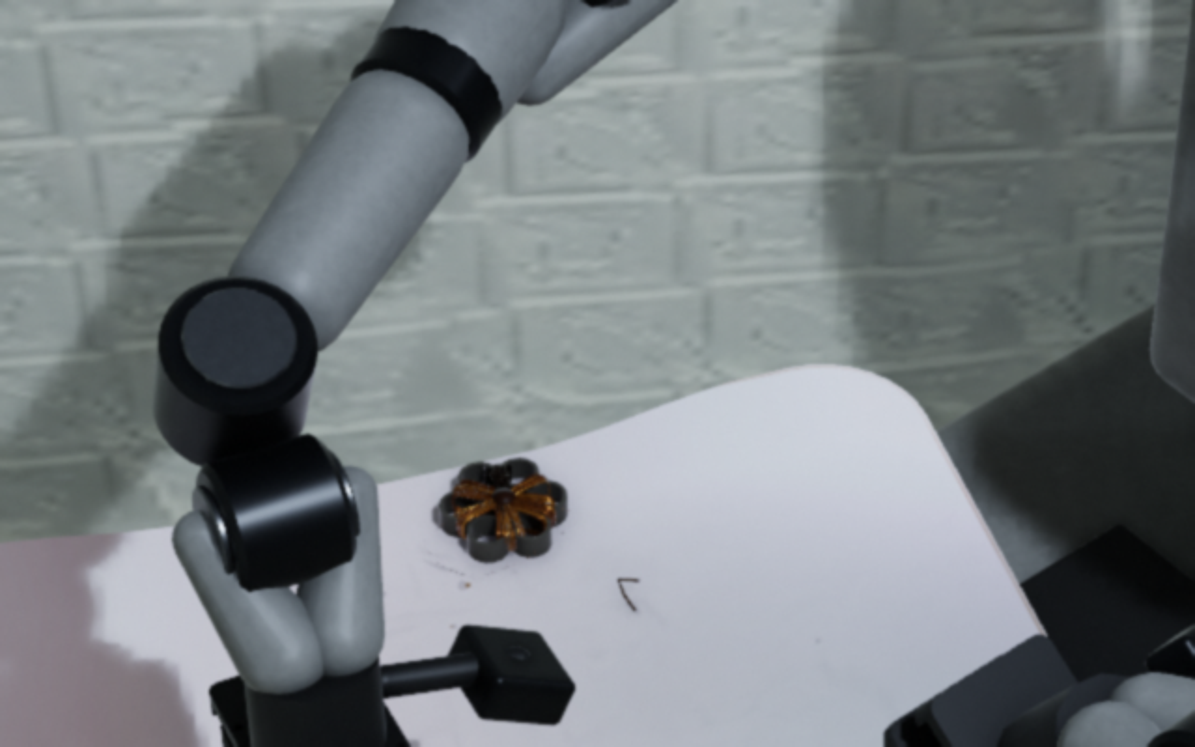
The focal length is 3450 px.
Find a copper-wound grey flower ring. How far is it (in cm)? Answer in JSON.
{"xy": [536, 510], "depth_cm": 174.6}
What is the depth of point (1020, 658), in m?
1.314
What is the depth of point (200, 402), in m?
1.368
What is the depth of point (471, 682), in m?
1.453
